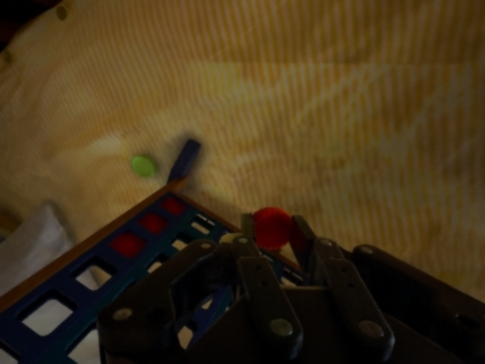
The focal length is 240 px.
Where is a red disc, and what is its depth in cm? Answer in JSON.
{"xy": [275, 227], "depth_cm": 16.8}
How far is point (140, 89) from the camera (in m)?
0.264
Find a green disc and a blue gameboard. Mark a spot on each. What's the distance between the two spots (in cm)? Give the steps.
Green disc: pixel (151, 169), depth ≈ 30.5 cm
Blue gameboard: pixel (65, 283), depth ≈ 15.5 cm
Offset across the image ≈ 8.1 cm
Depth offset = 30.5 − 15.5 = 15.0 cm
Total distance = √(offset across the image² + depth offset²) = √(8.1² + 15.0²) = 17.0 cm
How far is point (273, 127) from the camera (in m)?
0.247
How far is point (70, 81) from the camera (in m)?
0.286
